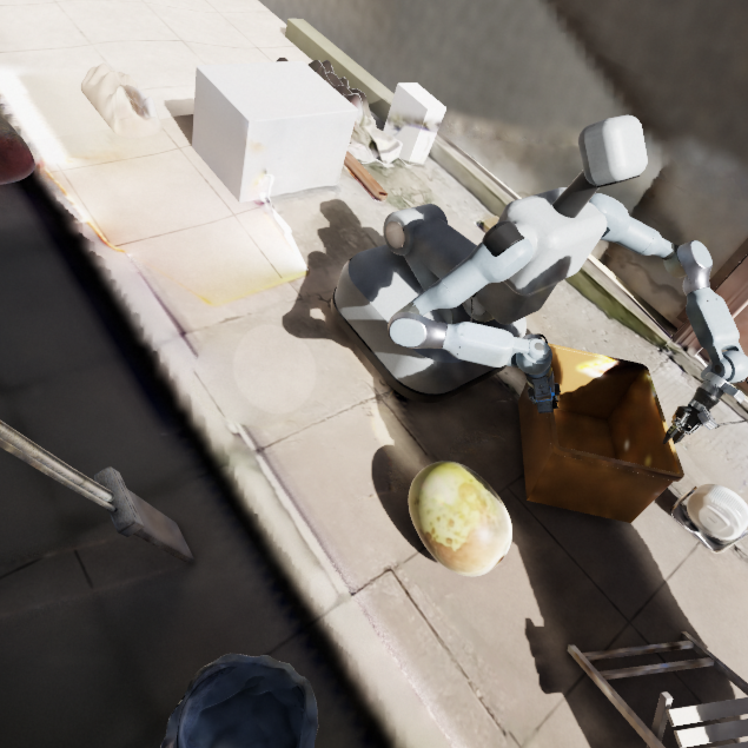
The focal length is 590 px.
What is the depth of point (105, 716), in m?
1.247
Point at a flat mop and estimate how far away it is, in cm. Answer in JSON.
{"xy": [118, 505], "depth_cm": 114.7}
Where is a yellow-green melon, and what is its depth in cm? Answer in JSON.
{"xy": [444, 505], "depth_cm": 155.9}
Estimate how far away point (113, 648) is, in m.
1.333
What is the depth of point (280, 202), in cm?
257.2
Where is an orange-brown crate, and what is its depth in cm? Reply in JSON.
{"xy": [586, 467], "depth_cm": 171.0}
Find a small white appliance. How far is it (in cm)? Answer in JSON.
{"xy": [713, 505], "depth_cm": 182.2}
